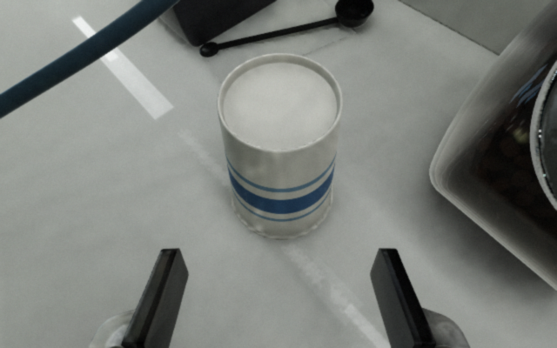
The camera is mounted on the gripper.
larger camera distance the black coffee scoop at 349,11 or the blue cable at 50,80 = black coffee scoop
the black coffee scoop at 349,11 distance from the surface at 84,143 (m) = 0.32
distance between the surface at 20,291 and the blue cable at 50,80 (m) = 0.17
the surface at 7,310 depth (m) = 0.19
depth to the surface at 255,265 (m) = 0.20
depth reading for the surface at 122,258 (m) = 0.21
more remote of the surface at 36,134 and the surface at 20,291 = surface at 36,134
